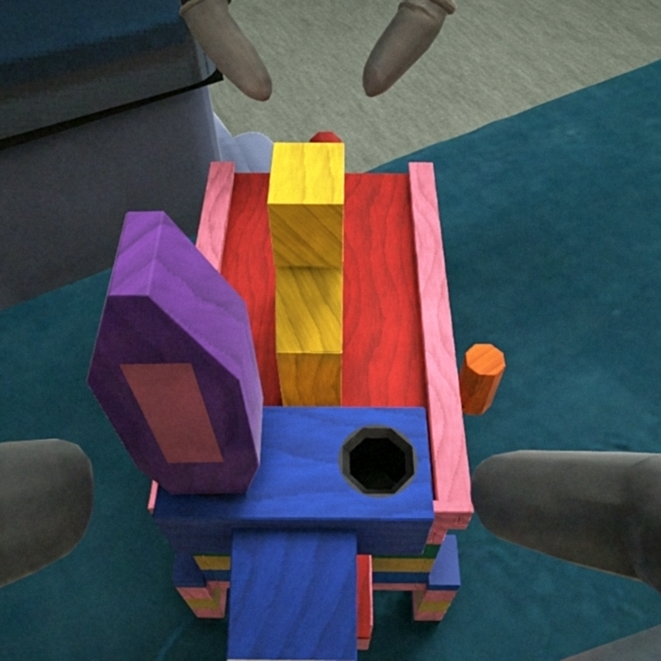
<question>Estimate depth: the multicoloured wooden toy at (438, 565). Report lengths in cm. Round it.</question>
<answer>21cm</answer>
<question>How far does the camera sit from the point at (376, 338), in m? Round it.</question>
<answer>0.19m</answer>
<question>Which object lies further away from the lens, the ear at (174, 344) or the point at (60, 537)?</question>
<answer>the point at (60, 537)</answer>
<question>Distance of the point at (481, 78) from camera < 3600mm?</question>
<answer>yes</answer>
